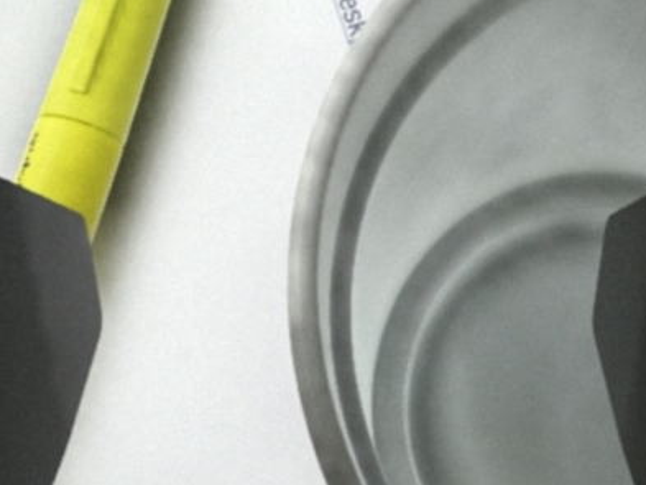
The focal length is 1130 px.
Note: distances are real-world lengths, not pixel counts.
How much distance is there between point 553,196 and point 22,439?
0.415ft

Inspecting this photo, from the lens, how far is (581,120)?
0.163m

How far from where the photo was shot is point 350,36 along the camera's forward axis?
226mm

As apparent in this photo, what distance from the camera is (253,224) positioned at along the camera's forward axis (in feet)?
0.710

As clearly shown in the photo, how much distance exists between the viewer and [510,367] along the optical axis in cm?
19.0

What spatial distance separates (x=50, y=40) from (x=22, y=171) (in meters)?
0.037

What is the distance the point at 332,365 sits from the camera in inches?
4.17

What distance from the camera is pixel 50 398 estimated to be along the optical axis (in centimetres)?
8.2

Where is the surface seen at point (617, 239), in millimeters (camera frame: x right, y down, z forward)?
(22, 0, 85)

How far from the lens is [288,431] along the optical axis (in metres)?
0.206

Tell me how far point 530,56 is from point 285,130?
3.64 inches

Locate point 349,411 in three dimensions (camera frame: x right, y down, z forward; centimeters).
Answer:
(0.2, 1.6, 10.6)

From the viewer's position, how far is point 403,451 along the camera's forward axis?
0.178 metres

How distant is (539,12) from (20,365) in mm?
73

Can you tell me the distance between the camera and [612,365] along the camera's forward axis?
0.088 m

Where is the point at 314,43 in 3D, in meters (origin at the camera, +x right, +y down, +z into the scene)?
(-0.002, -0.040, 0.226)
